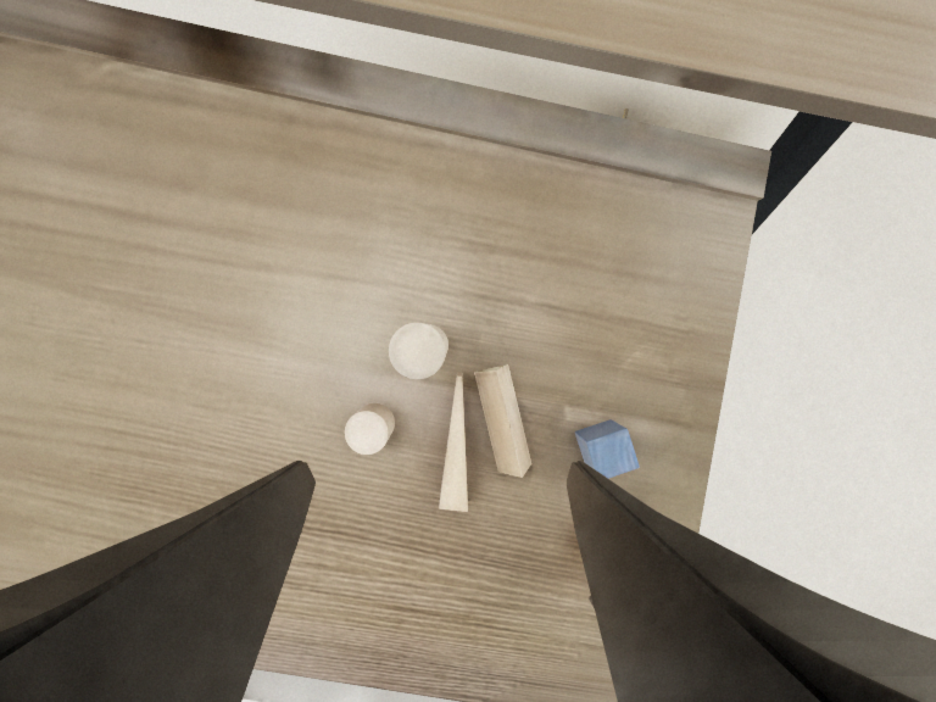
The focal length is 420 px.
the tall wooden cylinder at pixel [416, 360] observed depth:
21.4 centimeters
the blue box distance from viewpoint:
27.9 centimeters
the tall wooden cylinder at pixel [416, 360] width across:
3.0 centimeters
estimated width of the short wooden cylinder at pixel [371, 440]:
3.8 centimeters
